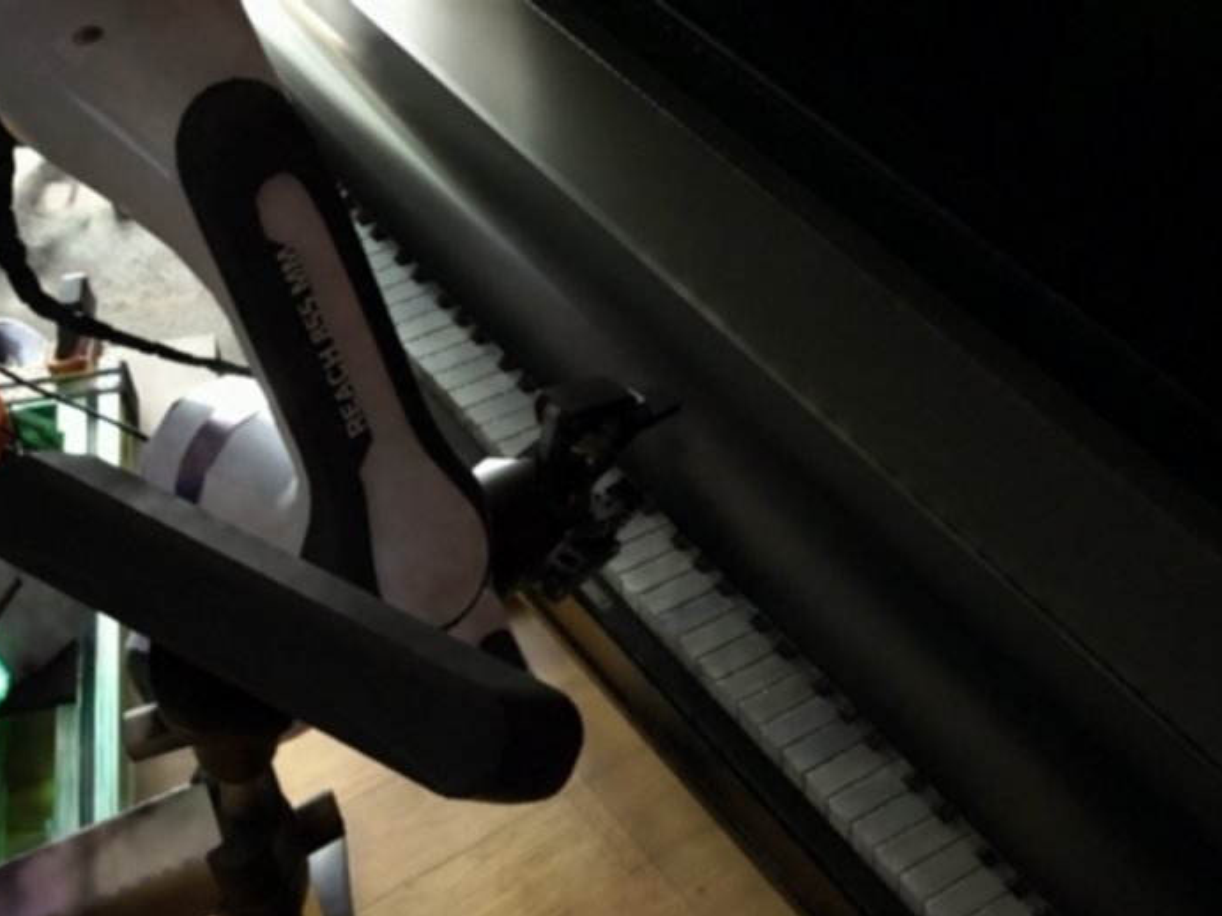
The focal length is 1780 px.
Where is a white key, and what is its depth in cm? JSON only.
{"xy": [805, 759], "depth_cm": 112.2}
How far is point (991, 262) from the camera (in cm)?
121.3
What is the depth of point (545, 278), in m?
1.160
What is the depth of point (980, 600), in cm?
103.4
